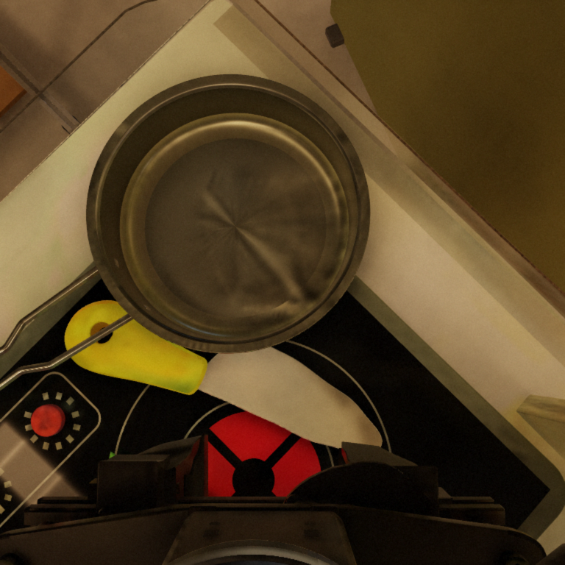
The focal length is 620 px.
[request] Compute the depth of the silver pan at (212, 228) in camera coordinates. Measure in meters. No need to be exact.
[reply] 0.25
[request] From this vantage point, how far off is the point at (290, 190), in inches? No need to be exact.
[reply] 10
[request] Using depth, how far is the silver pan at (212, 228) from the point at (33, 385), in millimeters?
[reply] 93
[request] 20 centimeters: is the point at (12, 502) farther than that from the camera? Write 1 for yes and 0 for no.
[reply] 1
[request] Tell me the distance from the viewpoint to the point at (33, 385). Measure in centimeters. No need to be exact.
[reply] 24
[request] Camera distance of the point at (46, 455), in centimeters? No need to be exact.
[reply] 24
